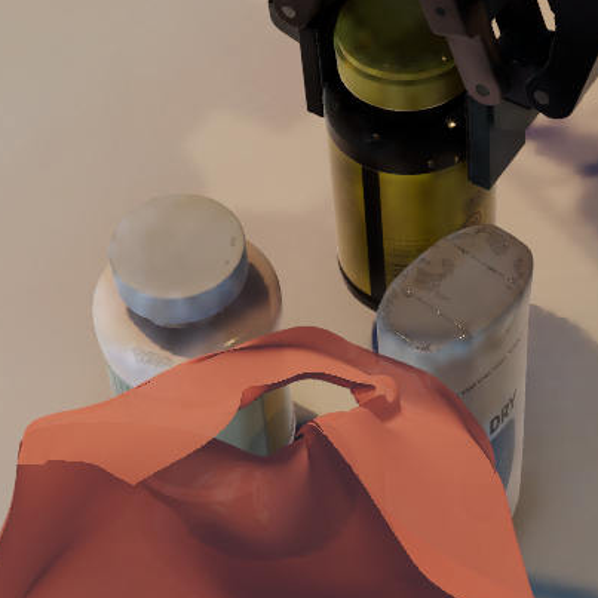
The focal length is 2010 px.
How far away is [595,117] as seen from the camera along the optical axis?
0.710 m

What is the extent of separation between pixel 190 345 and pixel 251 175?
0.493 ft

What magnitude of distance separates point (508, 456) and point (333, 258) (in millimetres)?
129

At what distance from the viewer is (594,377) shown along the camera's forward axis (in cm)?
64.2

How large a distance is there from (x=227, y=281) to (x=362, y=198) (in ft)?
0.173

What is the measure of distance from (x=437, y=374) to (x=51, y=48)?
290 millimetres

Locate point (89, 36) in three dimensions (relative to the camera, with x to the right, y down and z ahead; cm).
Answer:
(-7.9, -9.9, 75.1)

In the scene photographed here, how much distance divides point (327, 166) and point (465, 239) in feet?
0.597

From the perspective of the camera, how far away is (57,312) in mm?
672

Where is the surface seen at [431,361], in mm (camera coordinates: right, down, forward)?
(33, 16, 509)

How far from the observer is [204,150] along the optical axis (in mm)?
712

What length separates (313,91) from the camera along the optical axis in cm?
58.6

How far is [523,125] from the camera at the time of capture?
54.4 cm

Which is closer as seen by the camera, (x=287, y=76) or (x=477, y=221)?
(x=477, y=221)

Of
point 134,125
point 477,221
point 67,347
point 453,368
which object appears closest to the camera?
point 453,368

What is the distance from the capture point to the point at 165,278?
0.555 metres

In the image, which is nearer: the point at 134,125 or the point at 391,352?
the point at 391,352

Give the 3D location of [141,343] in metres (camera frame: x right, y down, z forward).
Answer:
(-0.044, 0.013, 0.567)

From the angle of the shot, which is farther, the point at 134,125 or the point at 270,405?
the point at 134,125

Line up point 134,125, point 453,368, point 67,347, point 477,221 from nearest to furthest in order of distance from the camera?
1. point 453,368
2. point 477,221
3. point 67,347
4. point 134,125

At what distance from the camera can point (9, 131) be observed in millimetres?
724

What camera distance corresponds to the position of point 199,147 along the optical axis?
0.713m

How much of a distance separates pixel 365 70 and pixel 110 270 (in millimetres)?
98
